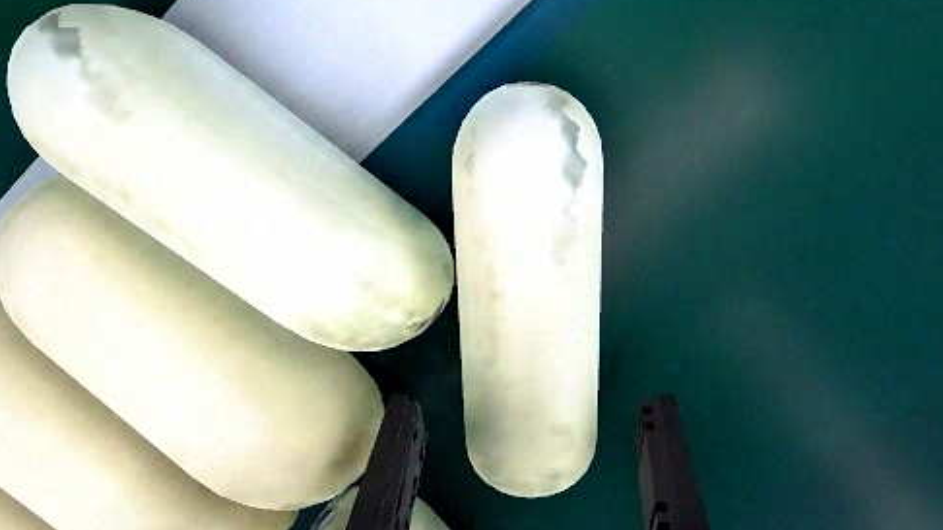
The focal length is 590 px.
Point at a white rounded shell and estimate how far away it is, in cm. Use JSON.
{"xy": [538, 362], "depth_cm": 11.3}
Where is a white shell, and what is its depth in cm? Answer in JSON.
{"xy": [115, 65], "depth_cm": 10.1}
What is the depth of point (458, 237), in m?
0.11
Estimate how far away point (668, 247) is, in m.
0.15
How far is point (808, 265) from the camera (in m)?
0.15
